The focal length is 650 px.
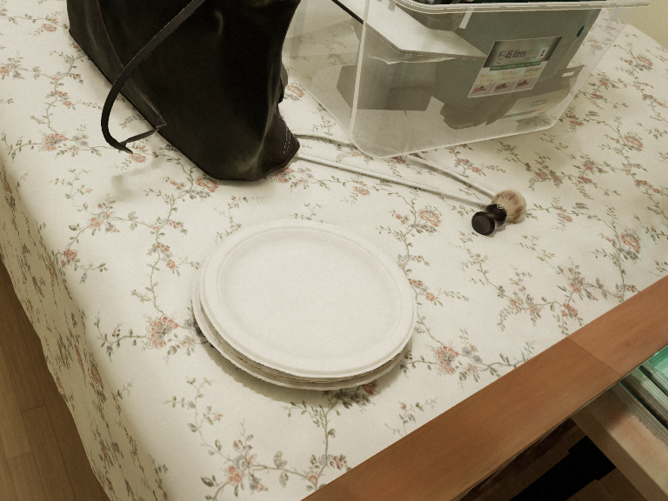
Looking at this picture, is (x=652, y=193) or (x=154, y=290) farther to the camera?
(x=652, y=193)

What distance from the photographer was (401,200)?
975 millimetres

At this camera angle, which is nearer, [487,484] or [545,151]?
[487,484]

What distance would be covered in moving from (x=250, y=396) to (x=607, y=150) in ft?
2.891

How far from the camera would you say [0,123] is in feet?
2.910

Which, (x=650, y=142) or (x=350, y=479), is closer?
(x=350, y=479)

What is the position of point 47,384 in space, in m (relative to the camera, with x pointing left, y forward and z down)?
(0.659, 1.459, 0.309)

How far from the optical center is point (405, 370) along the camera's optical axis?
751 millimetres

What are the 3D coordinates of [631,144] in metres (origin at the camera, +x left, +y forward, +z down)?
(-0.571, 1.264, -0.203)

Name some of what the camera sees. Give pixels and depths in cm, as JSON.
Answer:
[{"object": "black handbag", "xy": [201, 98], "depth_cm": 82.4}, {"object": "shaving brush", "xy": [502, 202], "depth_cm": 99.0}, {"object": "thin white curved rod", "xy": [357, 170], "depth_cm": 100.3}, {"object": "paper plate", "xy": [342, 308], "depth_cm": 75.8}]

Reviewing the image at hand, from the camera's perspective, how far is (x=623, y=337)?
0.722m

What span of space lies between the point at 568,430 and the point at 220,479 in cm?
74.4

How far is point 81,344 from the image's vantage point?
2.555 feet

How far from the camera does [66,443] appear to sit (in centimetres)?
138.2

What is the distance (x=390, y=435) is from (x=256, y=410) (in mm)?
146

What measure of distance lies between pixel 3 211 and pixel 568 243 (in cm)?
88.0

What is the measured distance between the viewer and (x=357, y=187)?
0.972 metres

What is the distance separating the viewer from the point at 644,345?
0.721 m
